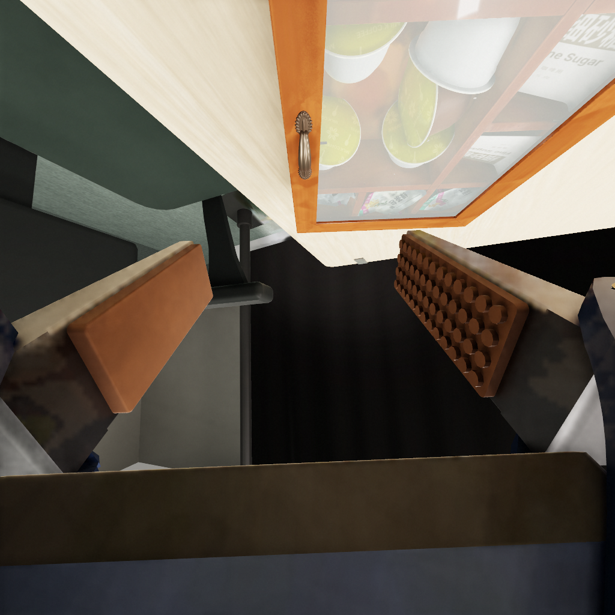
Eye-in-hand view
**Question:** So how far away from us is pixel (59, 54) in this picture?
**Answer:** The depth of pixel (59, 54) is 294 mm.

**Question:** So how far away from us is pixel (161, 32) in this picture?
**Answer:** The depth of pixel (161, 32) is 152 mm.

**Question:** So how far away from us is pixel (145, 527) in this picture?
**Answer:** The depth of pixel (145, 527) is 16 mm.

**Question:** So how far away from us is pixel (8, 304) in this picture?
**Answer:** The depth of pixel (8, 304) is 414 mm.

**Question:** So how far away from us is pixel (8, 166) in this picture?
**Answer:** The depth of pixel (8, 166) is 456 mm.

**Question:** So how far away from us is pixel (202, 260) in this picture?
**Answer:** The depth of pixel (202, 260) is 88 mm.

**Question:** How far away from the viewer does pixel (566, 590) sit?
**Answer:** The photo places pixel (566, 590) at a depth of 13 mm.

